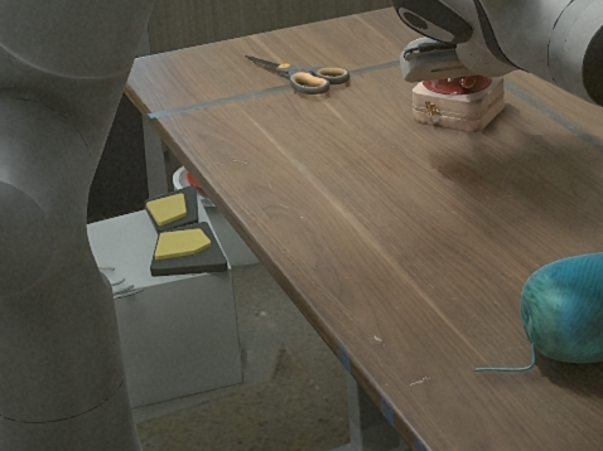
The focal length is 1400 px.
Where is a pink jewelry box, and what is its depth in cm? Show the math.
Location: (443, 114)
Edge pixels: (412, 109), (504, 102)
Size in the image = sqrt((504 - 412)**2 + (109 - 102)**2) = 92 px
True size ~ 12.6 cm
Distance from the camera = focal length * true size / size in the image = 1400 * 12.6 / 92 = 191.7 cm
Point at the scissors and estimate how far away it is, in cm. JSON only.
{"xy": [323, 79], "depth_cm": 196.2}
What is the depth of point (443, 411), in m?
1.298
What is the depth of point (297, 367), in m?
2.879
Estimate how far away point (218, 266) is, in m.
2.696
